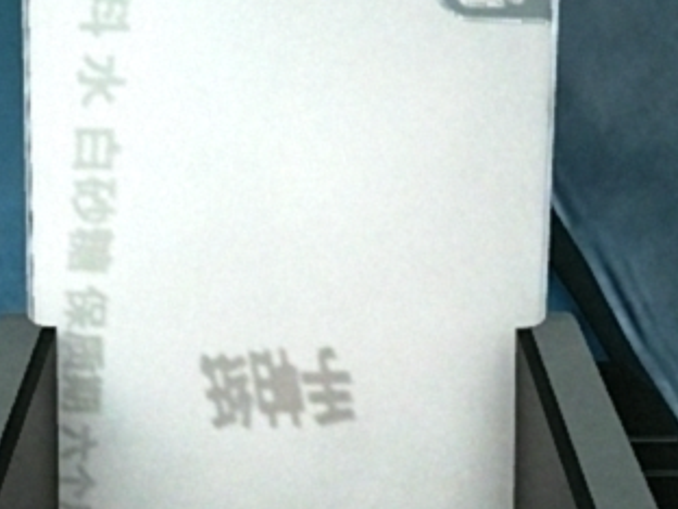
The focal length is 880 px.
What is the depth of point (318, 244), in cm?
9.0
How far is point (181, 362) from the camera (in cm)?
9.0
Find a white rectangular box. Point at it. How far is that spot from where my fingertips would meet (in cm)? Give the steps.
Where the fingertips would meet: pixel (285, 399), depth ≈ 9.8 cm
White rectangular box: pixel (198, 209), depth ≈ 9.0 cm
Forward = object depth - fingertip depth = 9.0 - 9.8 = -0.8 cm
Right of the fingertips ≈ -0.9 cm
Down from the fingertips ≈ -2.1 cm
Distance = sqrt(forward^2 + right^2 + down^2) = sqrt((-0.8)^2 + (-0.9)^2 + (-2.1)^2) = 2.4 cm
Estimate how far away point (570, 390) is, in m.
0.083
